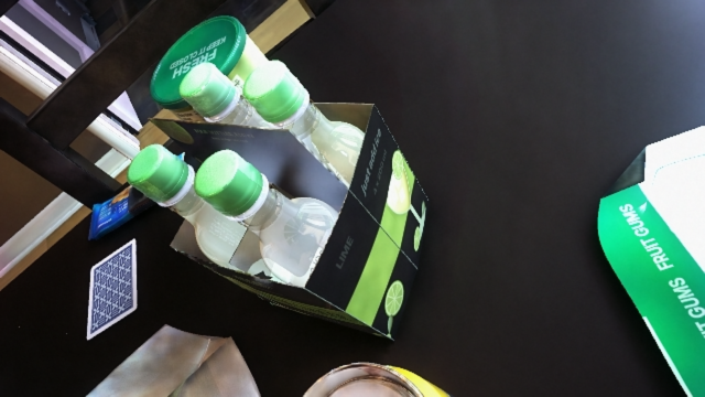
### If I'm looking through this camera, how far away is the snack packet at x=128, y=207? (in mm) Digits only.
500

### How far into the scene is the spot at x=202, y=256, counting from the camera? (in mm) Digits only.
297

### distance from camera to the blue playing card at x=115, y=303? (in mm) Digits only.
447

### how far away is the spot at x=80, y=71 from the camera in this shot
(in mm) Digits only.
515

